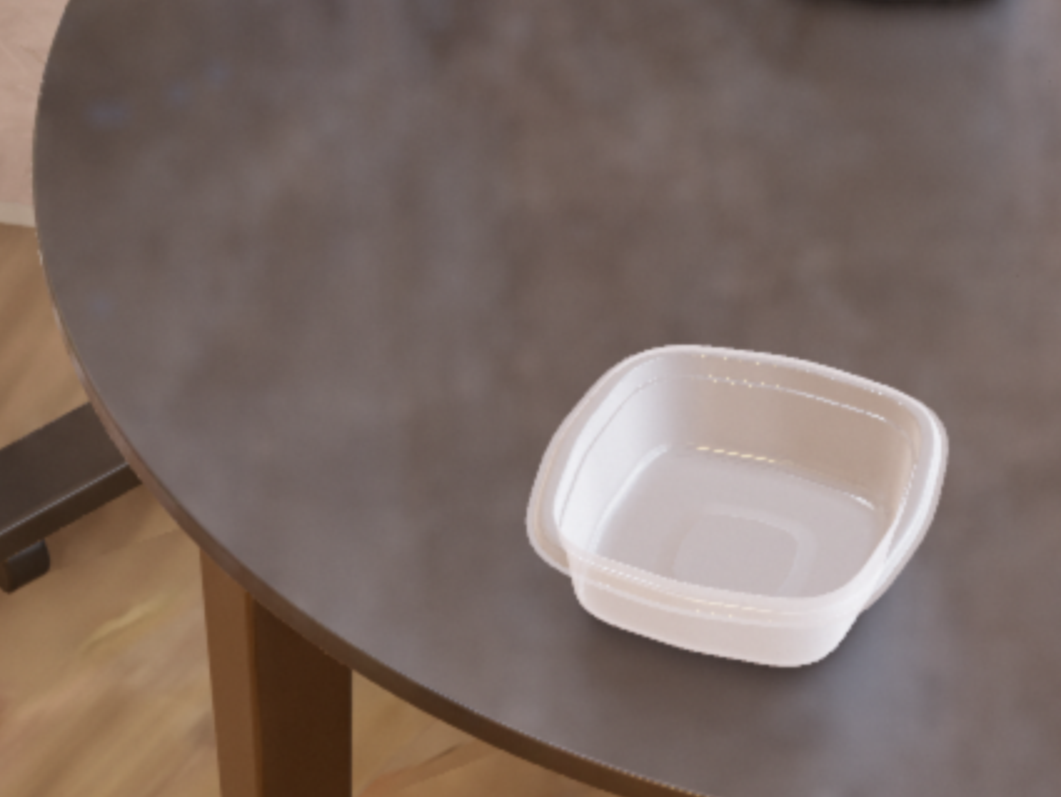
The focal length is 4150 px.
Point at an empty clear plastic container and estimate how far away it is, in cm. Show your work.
Position in the image: (665, 440)
Edges: (551, 439), (908, 558)
Span in pixels = √((908 - 551)² + (558 - 439)²) = 376 px
Physical span ≈ 17.7 cm
Distance from the camera = focal length · physical span / span in pixels = 4150 · 17.7 / 376 = 195.4 cm
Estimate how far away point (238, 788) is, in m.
2.175
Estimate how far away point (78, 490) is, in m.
2.953
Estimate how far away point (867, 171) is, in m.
2.139
